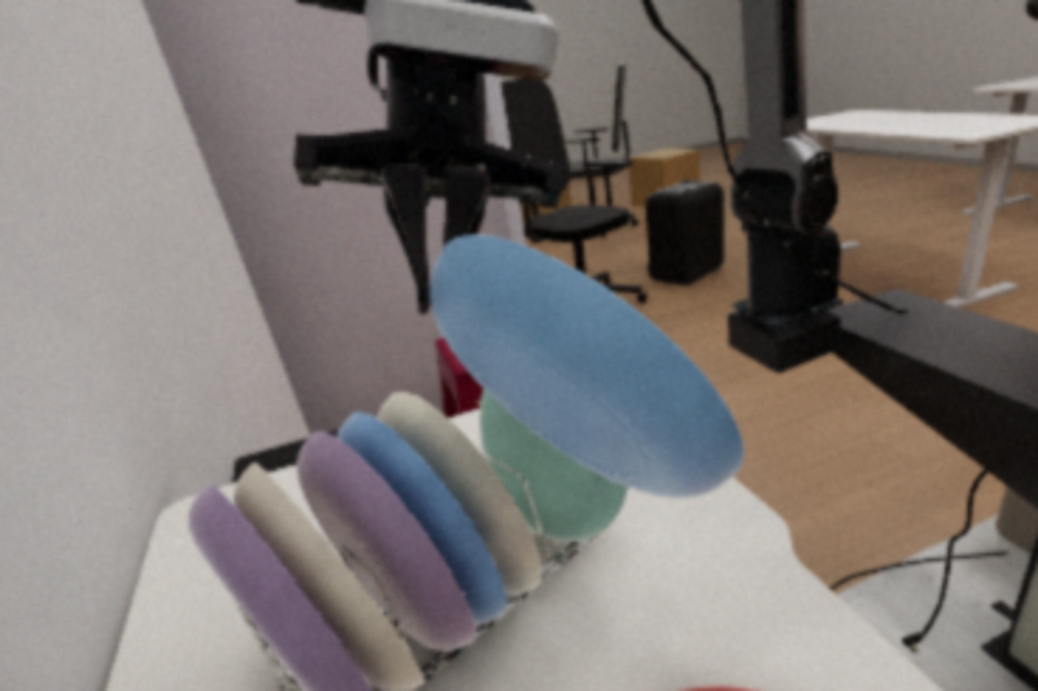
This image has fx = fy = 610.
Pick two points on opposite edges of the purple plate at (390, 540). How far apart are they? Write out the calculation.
Real span ≈ 17.9 cm
Edge pixels: (306, 443), (459, 646)
Span in the image = sqrt((459 - 306)^2 + (646 - 443)^2) = 254 px
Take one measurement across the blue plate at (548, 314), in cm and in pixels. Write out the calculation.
Real span ≈ 17.6 cm
Edge pixels: (437, 260), (729, 479)
Span in the image = sqrt((729 - 437)^2 + (479 - 260)^2) = 365 px
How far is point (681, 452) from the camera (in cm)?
28.0
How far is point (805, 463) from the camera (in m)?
1.885
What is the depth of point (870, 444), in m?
1.937
